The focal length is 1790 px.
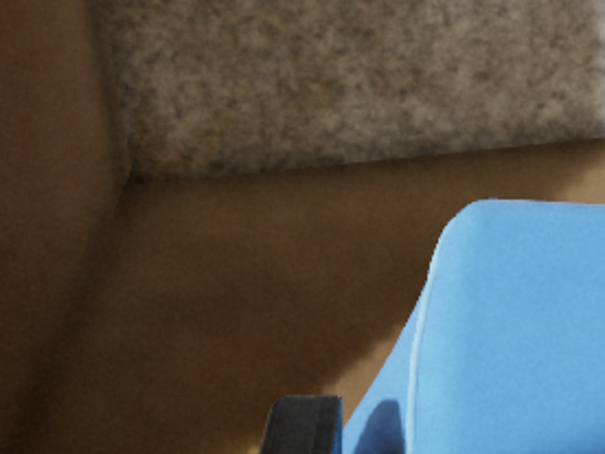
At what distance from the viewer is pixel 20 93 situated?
1.092 ft

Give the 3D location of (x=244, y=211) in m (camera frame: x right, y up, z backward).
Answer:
(-0.013, 0.003, -0.392)

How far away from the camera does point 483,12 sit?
38.7cm

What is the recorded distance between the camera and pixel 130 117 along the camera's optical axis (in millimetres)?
405

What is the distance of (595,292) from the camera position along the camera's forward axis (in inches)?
6.59

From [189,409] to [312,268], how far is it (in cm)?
5.5

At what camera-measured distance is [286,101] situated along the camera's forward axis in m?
0.400

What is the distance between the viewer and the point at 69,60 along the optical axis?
0.372 meters

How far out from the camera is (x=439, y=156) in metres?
0.403

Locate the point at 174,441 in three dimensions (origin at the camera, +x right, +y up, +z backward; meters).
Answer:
(-0.022, -0.036, -0.306)

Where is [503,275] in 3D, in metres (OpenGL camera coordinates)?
(0.019, -0.005, -0.170)

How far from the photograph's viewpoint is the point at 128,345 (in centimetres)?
34.2

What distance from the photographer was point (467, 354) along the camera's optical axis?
160 millimetres
